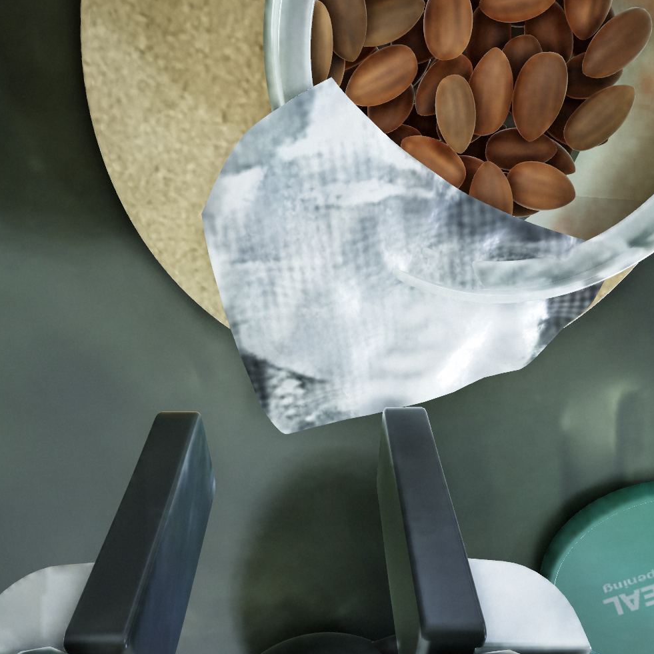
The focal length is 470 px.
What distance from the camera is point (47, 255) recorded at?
0.157 m

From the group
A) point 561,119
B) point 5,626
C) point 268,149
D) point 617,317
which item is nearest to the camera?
point 5,626

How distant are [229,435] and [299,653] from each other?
0.279 feet

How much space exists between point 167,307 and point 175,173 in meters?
0.046

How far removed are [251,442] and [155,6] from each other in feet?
0.463

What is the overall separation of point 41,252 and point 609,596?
9.82 inches

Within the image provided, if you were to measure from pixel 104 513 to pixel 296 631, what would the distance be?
98 mm

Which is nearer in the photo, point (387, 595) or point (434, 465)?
point (434, 465)

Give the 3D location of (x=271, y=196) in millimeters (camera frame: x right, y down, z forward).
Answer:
(-9, -22, 79)

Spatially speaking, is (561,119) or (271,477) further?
(271,477)

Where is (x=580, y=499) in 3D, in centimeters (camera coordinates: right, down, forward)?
(9.9, 6.7, 18.2)

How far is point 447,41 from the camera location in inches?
3.91

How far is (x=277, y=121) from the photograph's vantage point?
0.243 feet

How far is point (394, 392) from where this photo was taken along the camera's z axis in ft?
0.315

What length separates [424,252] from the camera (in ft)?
0.287

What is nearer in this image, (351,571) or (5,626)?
(5,626)

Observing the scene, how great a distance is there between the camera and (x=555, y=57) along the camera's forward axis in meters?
0.098

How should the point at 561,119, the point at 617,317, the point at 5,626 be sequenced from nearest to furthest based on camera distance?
the point at 5,626, the point at 561,119, the point at 617,317

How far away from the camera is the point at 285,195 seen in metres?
0.080

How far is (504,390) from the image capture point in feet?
0.554

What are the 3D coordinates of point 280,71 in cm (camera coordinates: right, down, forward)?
(-0.8, -4.3, 7.9)

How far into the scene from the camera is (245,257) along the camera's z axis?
0.081 metres

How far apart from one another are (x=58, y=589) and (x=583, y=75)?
13.5 centimetres
